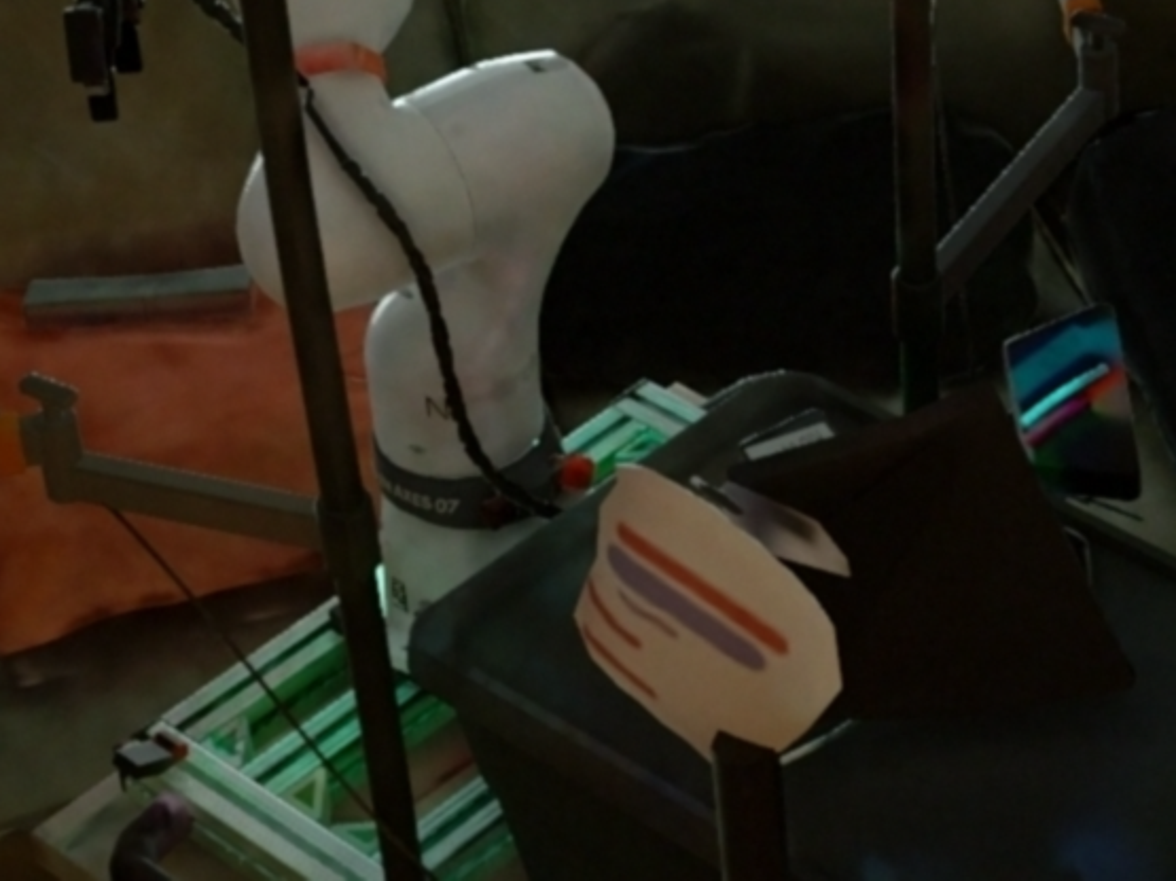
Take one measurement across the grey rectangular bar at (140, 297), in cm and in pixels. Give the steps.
Real span: about 19.3 cm
Edge pixels: (23, 306), (255, 290)
Apparent span = sqrt((255 - 23)^2 + (306 - 290)^2) = 233 px
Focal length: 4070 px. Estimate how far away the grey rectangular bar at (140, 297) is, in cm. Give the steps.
Depth = focal length * real span / apparent span = 4070 * 19.3 / 233 = 337.1 cm
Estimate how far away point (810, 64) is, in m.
3.525
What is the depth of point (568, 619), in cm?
248.1
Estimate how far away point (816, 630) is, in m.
2.074
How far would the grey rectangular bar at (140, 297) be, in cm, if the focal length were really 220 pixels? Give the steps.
Depth = focal length * real span / apparent span = 220 * 19.3 / 233 = 18.2 cm
